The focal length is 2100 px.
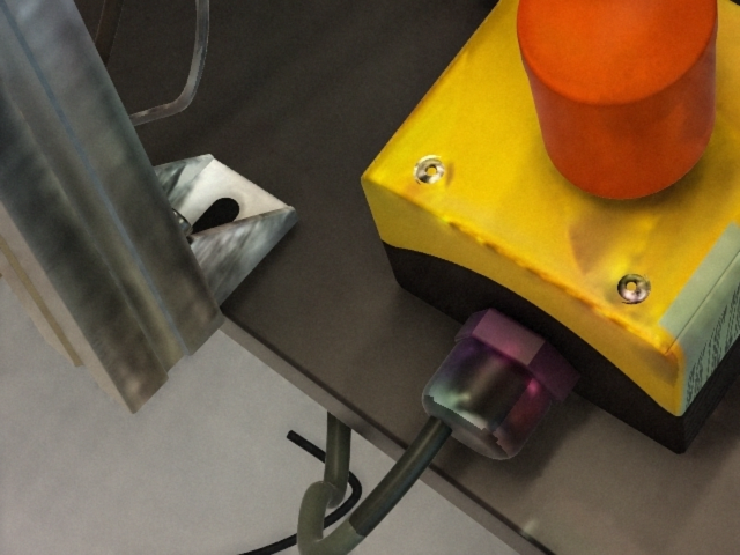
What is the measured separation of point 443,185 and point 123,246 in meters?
0.066

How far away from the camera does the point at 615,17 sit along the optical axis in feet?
1.225

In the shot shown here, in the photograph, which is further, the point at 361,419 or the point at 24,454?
the point at 24,454

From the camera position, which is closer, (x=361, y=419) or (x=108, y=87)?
(x=108, y=87)

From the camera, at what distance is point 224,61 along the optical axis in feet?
1.670

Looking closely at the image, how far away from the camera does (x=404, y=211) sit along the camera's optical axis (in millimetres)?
428

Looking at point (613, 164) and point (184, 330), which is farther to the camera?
point (184, 330)

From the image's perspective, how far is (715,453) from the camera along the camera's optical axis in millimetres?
445

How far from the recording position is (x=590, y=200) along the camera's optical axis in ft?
1.353

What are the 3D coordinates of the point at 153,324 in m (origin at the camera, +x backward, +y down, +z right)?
(-0.453, 0.010, -0.047)

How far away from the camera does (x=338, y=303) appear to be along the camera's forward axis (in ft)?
1.557

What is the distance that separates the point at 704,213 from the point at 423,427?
0.248 ft

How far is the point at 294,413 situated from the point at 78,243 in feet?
2.852

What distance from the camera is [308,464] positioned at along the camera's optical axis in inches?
49.55

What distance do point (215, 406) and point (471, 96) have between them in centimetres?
87.0

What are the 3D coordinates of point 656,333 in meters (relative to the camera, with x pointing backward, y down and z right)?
(-0.400, 0.011, 0.055)

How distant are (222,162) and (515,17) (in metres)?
0.093

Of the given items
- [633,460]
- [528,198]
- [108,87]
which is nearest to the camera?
[108,87]

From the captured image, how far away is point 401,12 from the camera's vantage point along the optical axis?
0.508 meters

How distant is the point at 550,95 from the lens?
0.379 meters

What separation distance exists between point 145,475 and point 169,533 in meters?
0.041

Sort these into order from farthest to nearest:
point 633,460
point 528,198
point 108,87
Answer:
1. point 633,460
2. point 528,198
3. point 108,87

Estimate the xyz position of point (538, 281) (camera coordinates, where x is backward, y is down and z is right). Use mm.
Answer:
(-411, 1, 33)
